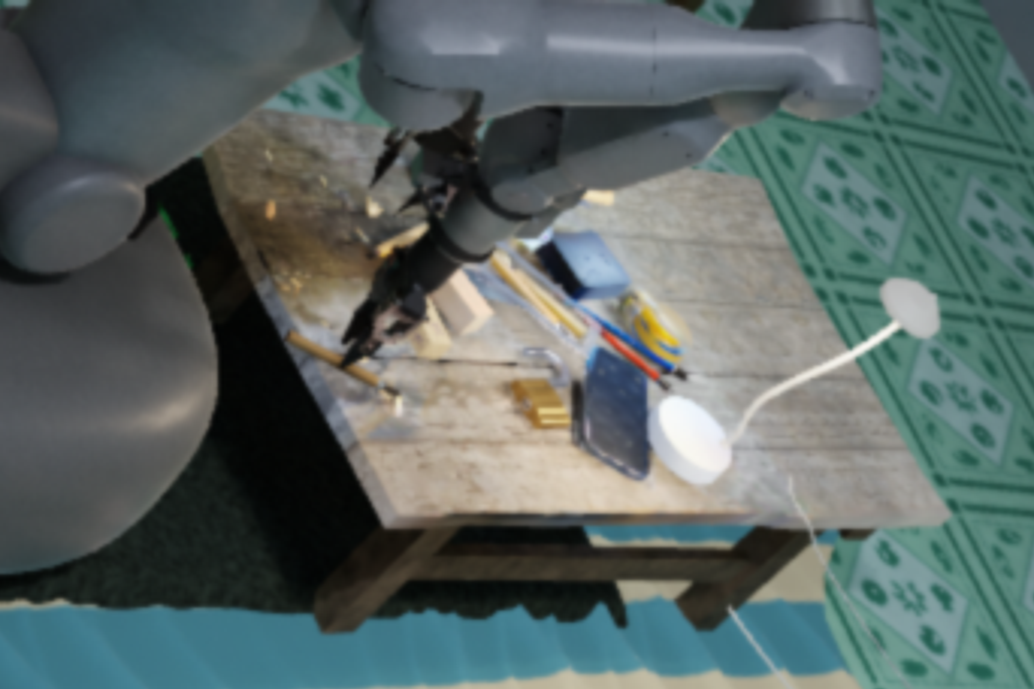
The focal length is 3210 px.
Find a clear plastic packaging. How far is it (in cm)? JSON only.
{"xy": [582, 339], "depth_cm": 345.1}
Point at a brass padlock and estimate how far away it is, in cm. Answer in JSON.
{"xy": [548, 412], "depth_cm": 332.6}
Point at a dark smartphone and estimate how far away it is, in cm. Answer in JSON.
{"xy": [624, 427], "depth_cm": 341.1}
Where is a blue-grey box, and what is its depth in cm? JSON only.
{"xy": [600, 279], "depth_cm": 353.4}
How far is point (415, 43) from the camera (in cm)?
261.7
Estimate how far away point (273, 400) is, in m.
3.52
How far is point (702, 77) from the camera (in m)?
2.69
